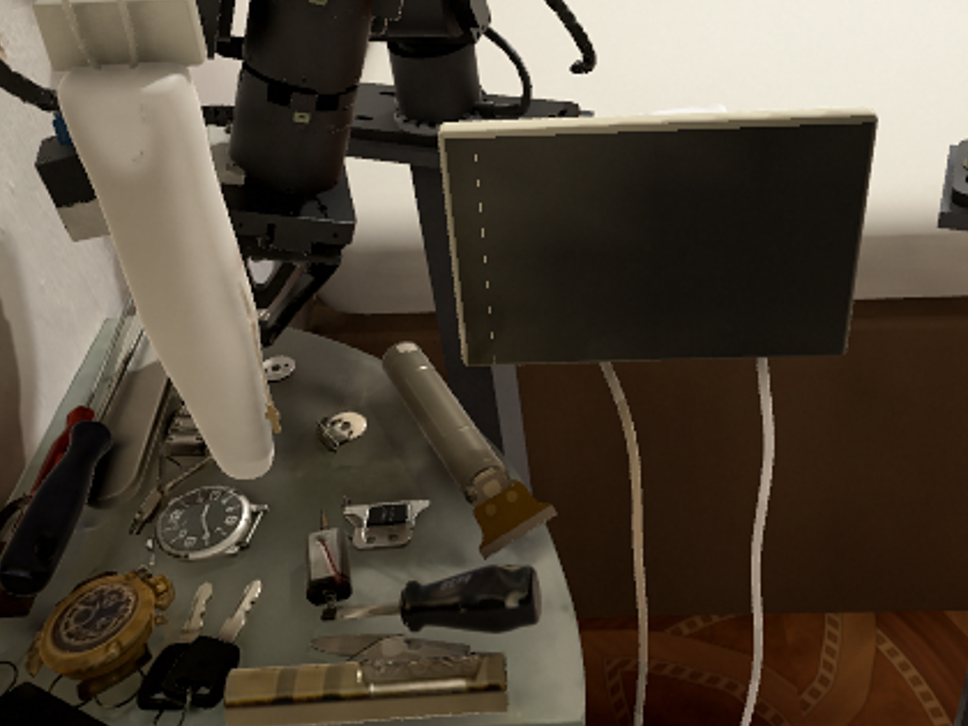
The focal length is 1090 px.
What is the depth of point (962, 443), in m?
1.160
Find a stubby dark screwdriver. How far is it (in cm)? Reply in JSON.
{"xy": [503, 595], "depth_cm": 44.2}
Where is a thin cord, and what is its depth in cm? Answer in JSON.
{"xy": [754, 558], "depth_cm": 38.5}
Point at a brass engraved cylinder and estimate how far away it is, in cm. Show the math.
Location: (261, 690)
Opposite edges: (223, 700), (506, 681)
Apparent size = sqrt((506 - 223)^2 + (700 - 681)^2) = 284 px
Actual size ≈ 10.8 cm
Depth = focal length * actual size / apparent size = 1090 * 10.8 / 284 = 41.5 cm
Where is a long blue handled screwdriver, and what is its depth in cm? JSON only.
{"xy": [51, 498], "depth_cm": 49.9}
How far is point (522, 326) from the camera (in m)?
0.312
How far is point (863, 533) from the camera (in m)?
1.240
